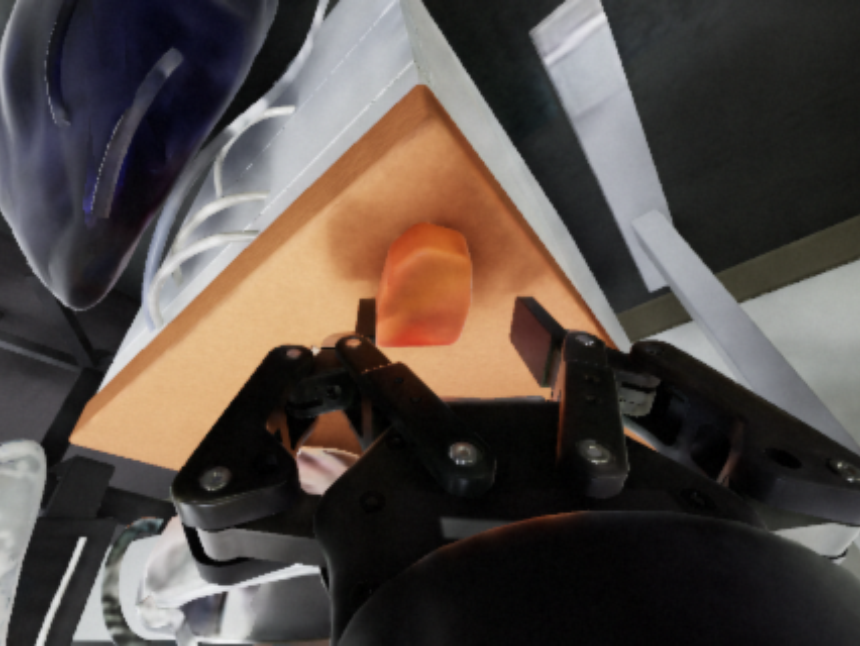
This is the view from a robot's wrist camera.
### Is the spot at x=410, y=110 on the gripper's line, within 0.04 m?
no

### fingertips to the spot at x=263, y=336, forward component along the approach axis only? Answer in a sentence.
The approach depth from the fingertips to the spot at x=263, y=336 is about 0.036 m.

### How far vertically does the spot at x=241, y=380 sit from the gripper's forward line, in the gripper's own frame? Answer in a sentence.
The up/down offset of the spot at x=241, y=380 from the tool axis, in the gripper's frame, is 0.076 m down.

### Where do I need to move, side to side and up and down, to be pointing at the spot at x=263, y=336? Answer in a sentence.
The sideways and vertical offset from the gripper's axis to the spot at x=263, y=336 is 0.094 m to the left and 0.033 m down.

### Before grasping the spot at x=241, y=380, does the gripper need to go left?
yes

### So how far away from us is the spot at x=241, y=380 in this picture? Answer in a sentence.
From the lens, the spot at x=241, y=380 is about 0.256 m away.

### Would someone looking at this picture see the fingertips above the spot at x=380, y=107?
No.

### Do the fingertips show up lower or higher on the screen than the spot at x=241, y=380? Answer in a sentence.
In the 2D image, the fingertips appear higher than the spot at x=241, y=380.

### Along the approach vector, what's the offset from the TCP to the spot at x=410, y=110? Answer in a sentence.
Moving straight along its axis, the tool tip reaches the level of the spot at x=410, y=110 after 0.011 m.

